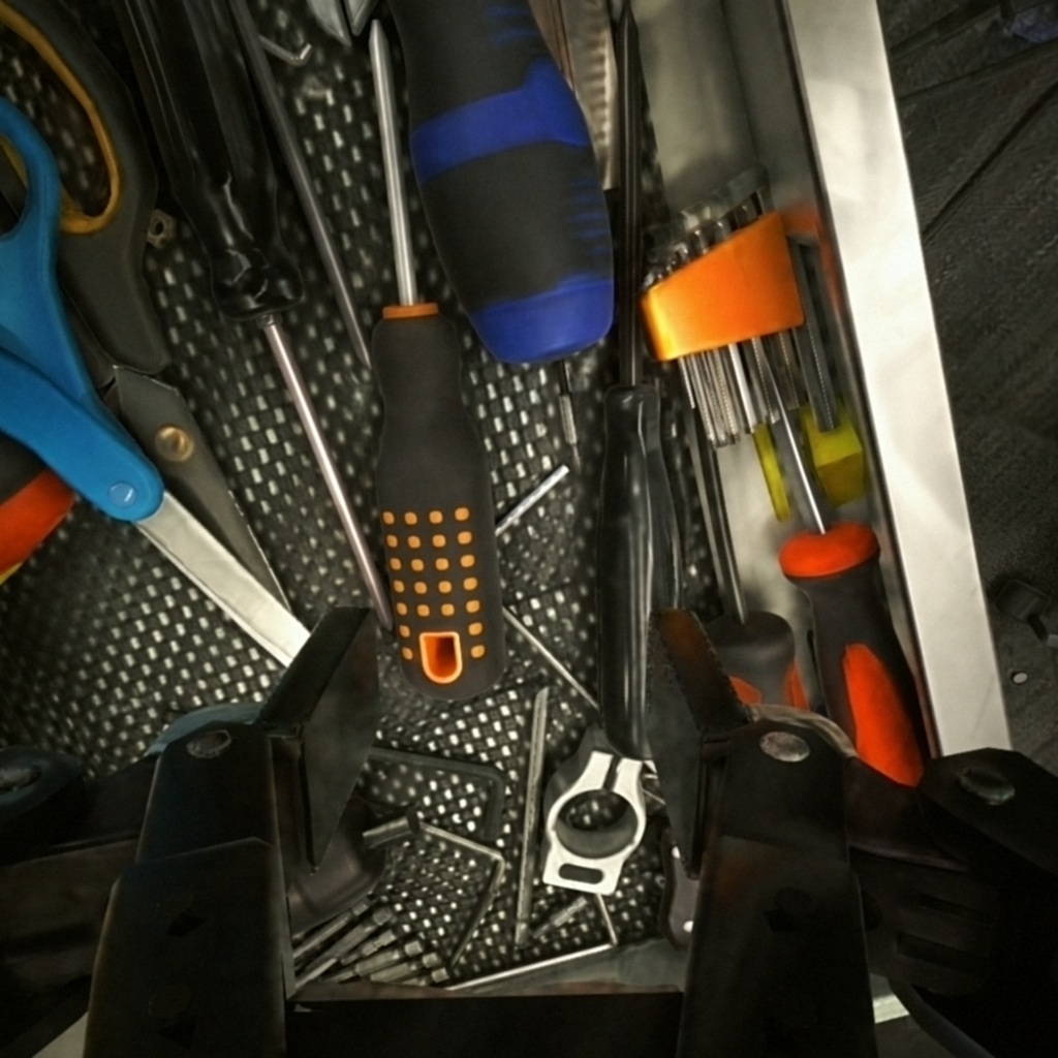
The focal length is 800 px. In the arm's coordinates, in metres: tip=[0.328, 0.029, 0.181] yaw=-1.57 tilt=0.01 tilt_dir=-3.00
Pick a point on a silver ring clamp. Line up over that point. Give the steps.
Silver ring clamp: at (592, 864)
Where the gripper would land: (518, 498)
Gap right in the image ≈ 0.023 m
Gap up in the image ≈ -0.115 m
Image right, in the arm's axes = (cos(yaw), sin(yaw)) = (cos(-1.57), sin(-1.57)) = (0.001, -1.000)
Image up, in the arm's axes = (-sin(yaw), cos(yaw)) = (1.000, 0.001)
Move = gap right × image right + gap up × image up = 0.023 × (0.001, -1.000) + (-0.115) × (1.000, 0.001) = (-0.115, -0.023) m
New position = tip + move = (0.328, 0.029) + (-0.115, -0.023) = (0.213, 0.006) m
Length of the move = √((-0.115)² + (-0.023)²) = 0.117 m
Lined up to begin with (within 0.02 m)? 0.117 ≥ 0.02, so no
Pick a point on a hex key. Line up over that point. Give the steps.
Hex key: at (558, 958)
Where the gripper would land: (518, 498)
Gap right in the image ≈ 0.014 m
Gap up in the image ≈ -0.163 m
Image right, in the arm's axes = (cos(yaw), sin(yaw)) = (cos(-1.57), sin(-1.57)) = (0.001, -1.000)
Image up, in the arm's axes = (-sin(yaw), cos(yaw)) = (1.000, 0.001)
Move = gap right × image right + gap up × image up = 0.014 × (0.001, -1.000) + (-0.163) × (1.000, 0.001) = (-0.163, -0.014) m
New position = tip + move = (0.328, 0.029) + (-0.163, -0.014) = (0.165, 0.015) m
Length of the move = √((-0.163)² + (-0.014)²) = 0.164 m
Lined up to begin with (within 0.02 m)? 0.164 ≥ 0.02, so no
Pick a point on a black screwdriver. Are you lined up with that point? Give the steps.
Black screwdriver: at (440, 610)
Where the gripper would land: (518, 498)
Gap right in the image ≈ -0.020 m
Gap up in the image ≈ -0.021 m
Image right, in the arm's axes = (cos(yaw), sin(yaw)) = (cos(-1.57), sin(-1.57)) = (0.001, -1.000)
Image up, in the arm's axes = (-sin(yaw), cos(yaw)) = (1.000, 0.001)
Move = gap right × image right + gap up × image up = -0.020 × (0.001, -1.000) + (-0.021) × (1.000, 0.001) = (-0.021, 0.020) m
New position = tip + move = (0.328, 0.029) + (-0.021, 0.020) = (0.307, 0.049) m
Length of the move = √((-0.021)² + 0.020²) = 0.029 m
Lined up (within 0.02 m)? 0.029 ≥ 0.02, so no
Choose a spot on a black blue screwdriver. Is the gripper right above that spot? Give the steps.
Black blue screwdriver: at (536, 306)
Where the gripper would land: (518, 498)
Gap right in the image ≈ 0.004 m
Gap up in the image ≈ 0.055 m
Image right, in the arm's axes = (cos(yaw), sin(yaw)) = (cos(-1.57), sin(-1.57)) = (0.001, -1.000)
Image up, in the arm's axes = (-sin(yaw), cos(yaw)) = (1.000, 0.001)
Move = gap right × image right + gap up × image up = 0.004 × (0.001, -1.000) + 0.055 × (1.000, 0.001) = (0.055, -0.004) m
New position = tip + move = (0.328, 0.029) + (0.055, -0.004) = (0.383, 0.025) m
Length of the move = √(0.055² + (-0.004)²) = 0.055 m
Lined up (within 0.02 m)? 0.055 ≥ 0.02, so no
